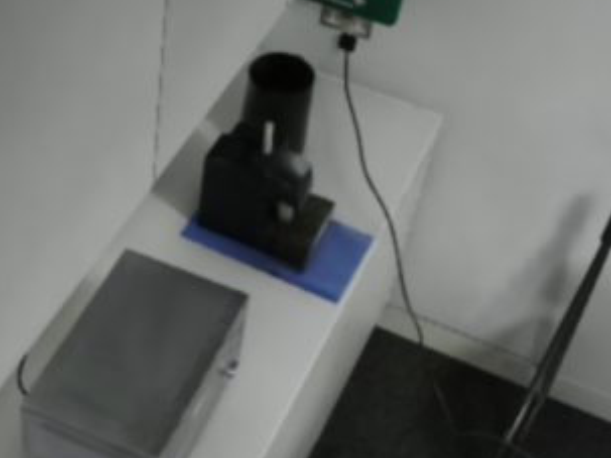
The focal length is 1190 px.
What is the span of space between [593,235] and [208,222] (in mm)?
1149

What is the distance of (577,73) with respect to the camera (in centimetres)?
307.6

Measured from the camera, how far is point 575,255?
11.351ft

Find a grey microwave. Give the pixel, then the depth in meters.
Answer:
(138,422), 2.182 meters

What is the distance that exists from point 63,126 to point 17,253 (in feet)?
0.610

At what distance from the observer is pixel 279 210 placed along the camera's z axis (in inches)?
110.77

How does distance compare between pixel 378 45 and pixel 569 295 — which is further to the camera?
pixel 569 295

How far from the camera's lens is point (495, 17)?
3.058 metres

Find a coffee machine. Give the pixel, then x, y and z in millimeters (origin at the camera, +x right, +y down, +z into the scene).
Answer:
[247,184], at (-135, -102, 2738)

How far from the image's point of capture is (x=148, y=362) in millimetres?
2282

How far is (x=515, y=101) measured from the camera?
3.201m

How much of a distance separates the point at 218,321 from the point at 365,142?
0.984 m

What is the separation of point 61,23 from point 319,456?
2317 millimetres

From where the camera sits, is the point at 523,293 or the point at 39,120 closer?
the point at 39,120

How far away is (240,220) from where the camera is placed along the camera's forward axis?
111.18 inches

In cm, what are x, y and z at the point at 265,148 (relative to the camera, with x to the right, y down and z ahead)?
(-9.3, -18.4, 271.9)

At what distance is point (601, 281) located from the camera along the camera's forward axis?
3.486 metres

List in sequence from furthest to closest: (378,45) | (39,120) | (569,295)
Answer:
(569,295) > (378,45) > (39,120)

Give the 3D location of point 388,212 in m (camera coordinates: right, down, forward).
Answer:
(0.205, -0.041, 3.030)
